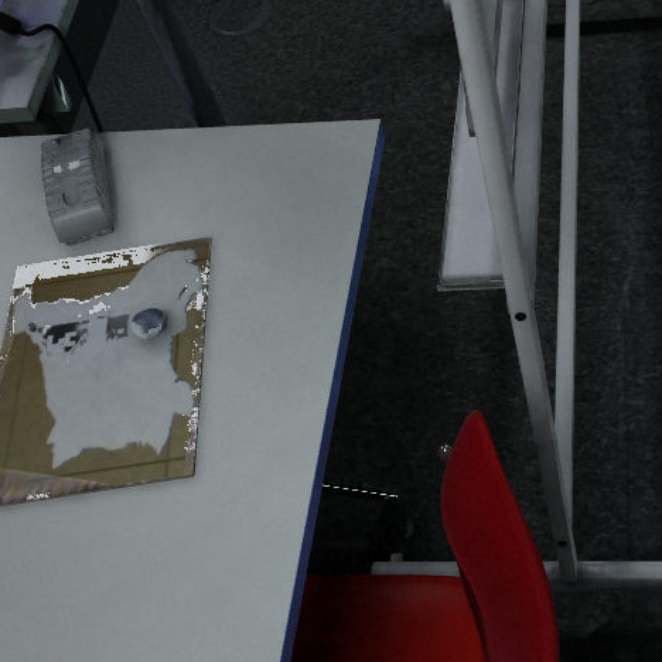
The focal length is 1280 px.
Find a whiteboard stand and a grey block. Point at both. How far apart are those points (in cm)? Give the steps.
Whiteboard stand: pixel (481, 249), depth: about 135.4 cm
Grey block: pixel (72, 174), depth: about 134.4 cm
Offset across the image: about 43.8 cm
Depth offset = 135.4 - 134.4 = 1.0 cm
Straight-line distance = sqrt(offset across the image^2 + depth offset^2) = sqrt(43.8^2 + 1.0^2) = 43.8 cm
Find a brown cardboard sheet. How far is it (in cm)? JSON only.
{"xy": [70, 416], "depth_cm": 120.6}
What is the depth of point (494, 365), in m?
2.09
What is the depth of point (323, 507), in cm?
196.9
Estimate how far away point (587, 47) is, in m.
2.54
